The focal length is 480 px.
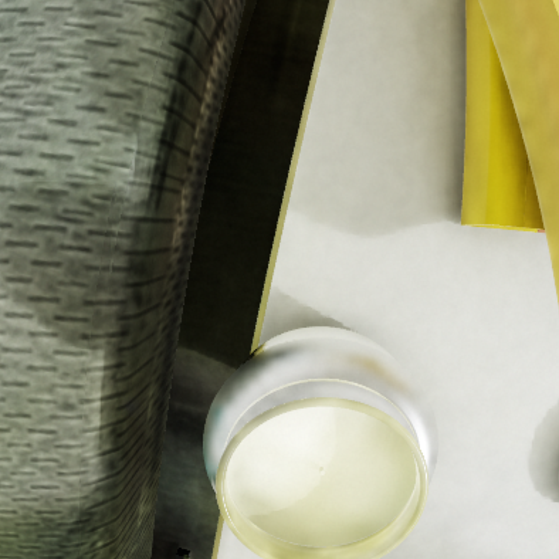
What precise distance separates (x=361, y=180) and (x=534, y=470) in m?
0.151

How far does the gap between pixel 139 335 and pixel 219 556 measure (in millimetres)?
133

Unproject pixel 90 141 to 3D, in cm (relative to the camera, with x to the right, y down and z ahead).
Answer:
(-9.8, -6.9, 22.5)

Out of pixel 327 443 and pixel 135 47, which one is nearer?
pixel 327 443

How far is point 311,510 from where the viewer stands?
143 mm

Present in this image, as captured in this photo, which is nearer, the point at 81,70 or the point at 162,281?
the point at 81,70

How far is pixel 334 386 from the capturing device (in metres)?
0.131

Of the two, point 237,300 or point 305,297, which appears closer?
point 305,297

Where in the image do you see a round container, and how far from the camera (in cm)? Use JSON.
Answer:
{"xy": [362, 461], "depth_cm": 14.0}

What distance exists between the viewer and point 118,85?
22.5 cm

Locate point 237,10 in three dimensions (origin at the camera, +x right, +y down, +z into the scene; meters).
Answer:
(-0.035, -0.204, 0.323)

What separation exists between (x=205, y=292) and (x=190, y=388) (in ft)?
0.454

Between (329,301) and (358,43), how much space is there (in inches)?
4.02

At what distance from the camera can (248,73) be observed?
0.602 m

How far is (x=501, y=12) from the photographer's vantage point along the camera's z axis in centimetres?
10.7

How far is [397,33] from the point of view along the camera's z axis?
6.61 inches

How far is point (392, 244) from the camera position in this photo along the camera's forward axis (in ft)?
0.583

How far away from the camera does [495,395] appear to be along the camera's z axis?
0.182 meters
